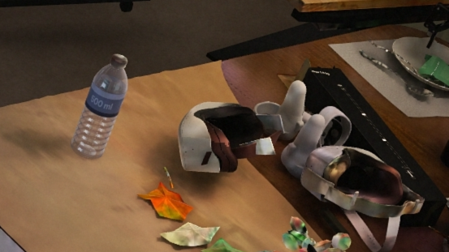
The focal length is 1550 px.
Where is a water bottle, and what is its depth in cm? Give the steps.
Position in the image: (105, 86)
Endpoints: (83, 157), (121, 55)
Apparent span = √((121 − 83)² + (157 − 55)²) = 109 px
Physical span ≈ 20.1 cm
Distance from the camera = focal length × physical span / apparent span = 1550 × 20.1 / 109 = 285.8 cm
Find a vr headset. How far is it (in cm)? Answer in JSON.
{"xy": [203, 136], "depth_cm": 274.9}
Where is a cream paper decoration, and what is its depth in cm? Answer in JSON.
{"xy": [202, 236], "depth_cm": 264.4}
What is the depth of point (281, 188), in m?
2.887
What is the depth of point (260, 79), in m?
3.219
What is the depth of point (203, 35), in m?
5.078
